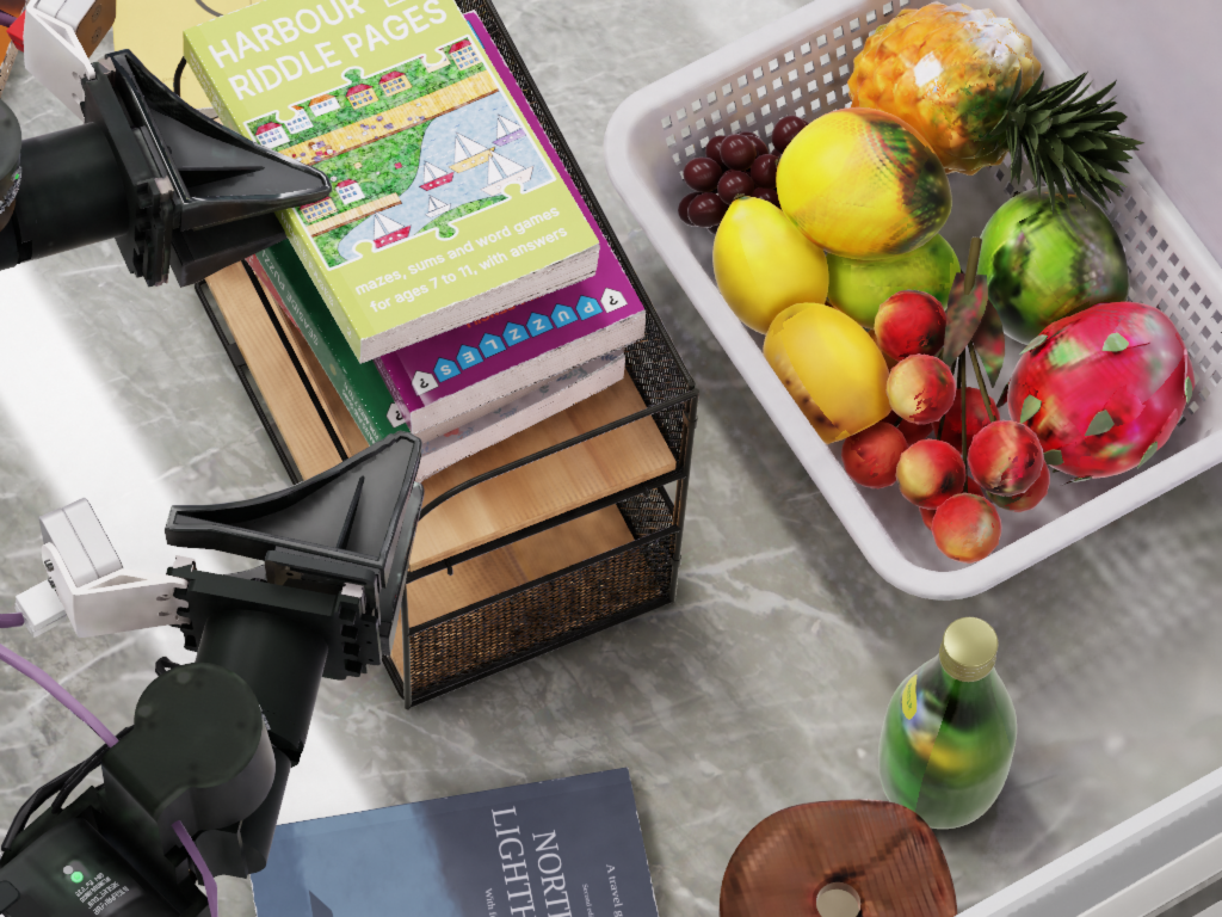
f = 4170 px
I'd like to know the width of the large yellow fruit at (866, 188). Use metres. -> 0.09
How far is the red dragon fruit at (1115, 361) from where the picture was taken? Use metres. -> 2.26
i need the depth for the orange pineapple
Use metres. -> 2.30
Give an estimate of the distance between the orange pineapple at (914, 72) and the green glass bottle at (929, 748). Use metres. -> 0.39
